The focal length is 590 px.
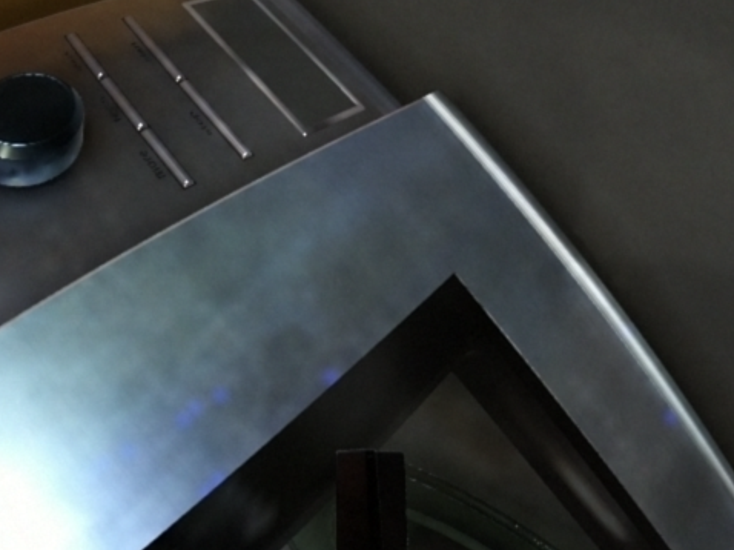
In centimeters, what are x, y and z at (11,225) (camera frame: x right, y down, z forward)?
(-8.2, -1.1, 11.8)

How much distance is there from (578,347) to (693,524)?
75mm

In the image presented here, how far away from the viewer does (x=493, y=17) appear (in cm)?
18.1

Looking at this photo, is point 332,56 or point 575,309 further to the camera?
point 332,56

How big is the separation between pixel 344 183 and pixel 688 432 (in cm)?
14.4

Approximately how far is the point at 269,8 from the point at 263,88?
0.046 meters

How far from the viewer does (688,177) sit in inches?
6.51

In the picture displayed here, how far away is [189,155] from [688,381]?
0.192 metres

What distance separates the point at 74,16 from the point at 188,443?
0.137m

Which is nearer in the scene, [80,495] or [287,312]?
[80,495]

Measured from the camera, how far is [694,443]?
177mm

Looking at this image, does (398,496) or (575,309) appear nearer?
(398,496)

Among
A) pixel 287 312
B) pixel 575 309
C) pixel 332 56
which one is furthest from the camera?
pixel 332 56

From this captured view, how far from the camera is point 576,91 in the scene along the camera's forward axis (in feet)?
0.578

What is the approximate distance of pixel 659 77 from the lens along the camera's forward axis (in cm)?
15.6

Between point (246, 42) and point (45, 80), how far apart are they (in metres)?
0.077

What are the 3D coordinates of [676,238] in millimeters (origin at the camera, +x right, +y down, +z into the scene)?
(104, -12, 178)

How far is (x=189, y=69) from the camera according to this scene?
0.544 ft

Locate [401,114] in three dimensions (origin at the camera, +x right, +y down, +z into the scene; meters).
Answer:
(0.011, -0.049, 0.173)

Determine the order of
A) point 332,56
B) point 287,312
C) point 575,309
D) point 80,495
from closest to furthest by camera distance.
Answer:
point 80,495 → point 287,312 → point 575,309 → point 332,56

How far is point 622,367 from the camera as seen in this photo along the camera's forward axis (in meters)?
0.173

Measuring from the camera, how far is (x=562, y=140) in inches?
7.41

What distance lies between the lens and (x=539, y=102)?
187 millimetres
